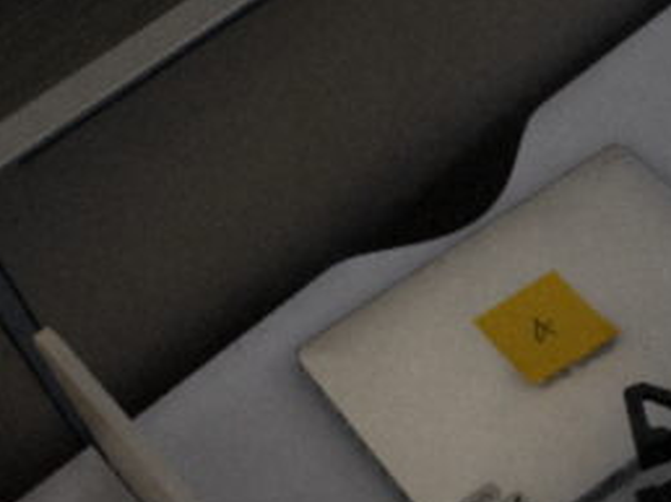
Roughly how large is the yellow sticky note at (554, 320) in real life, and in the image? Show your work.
Real size: about 7.7 cm
Edge pixels: (502, 356), (584, 301)
Apparent size = sqrt((584 - 502)^2 + (356 - 301)^2) = 99 px
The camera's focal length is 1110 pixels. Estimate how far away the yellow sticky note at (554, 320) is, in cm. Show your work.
Depth = focal length * real size / apparent size = 1110 * 7.7 / 99 = 86.3 cm
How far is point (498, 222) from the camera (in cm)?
87.7
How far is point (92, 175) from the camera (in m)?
0.69
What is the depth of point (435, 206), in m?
1.01
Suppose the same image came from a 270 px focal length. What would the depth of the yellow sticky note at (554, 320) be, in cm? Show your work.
Depth = focal length * real size / apparent size = 270 * 7.7 / 99 = 21.0 cm
